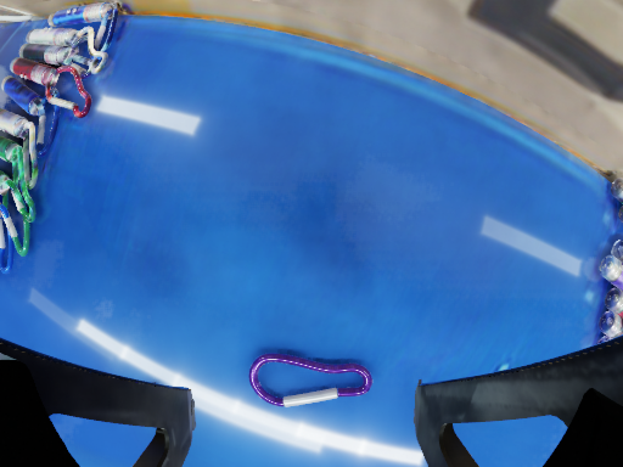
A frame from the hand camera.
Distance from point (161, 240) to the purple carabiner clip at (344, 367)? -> ~0.090 m
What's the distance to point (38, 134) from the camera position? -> I'd say 0.127 m.
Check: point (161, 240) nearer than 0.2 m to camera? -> Yes
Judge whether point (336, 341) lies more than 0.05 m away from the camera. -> Yes
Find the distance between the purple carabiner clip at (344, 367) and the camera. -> It's roughly 0.111 m from the lens.
